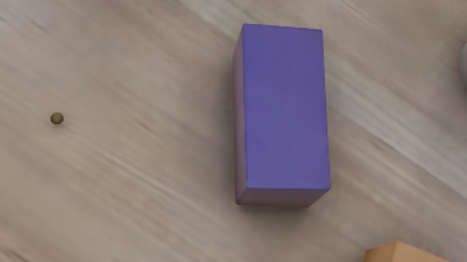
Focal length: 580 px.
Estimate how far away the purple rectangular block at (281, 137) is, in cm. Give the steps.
Physical span: about 8.3 cm
Edges: (278, 25), (283, 207)
Span in pixels = sqrt((283 - 278)^2 + (207 - 25)^2) = 182 px
Depth = focal length * physical span / span in pixels = 580 * 8.3 / 182 = 26.5 cm
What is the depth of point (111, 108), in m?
0.276
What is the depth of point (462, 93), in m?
0.319
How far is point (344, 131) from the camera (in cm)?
29.8
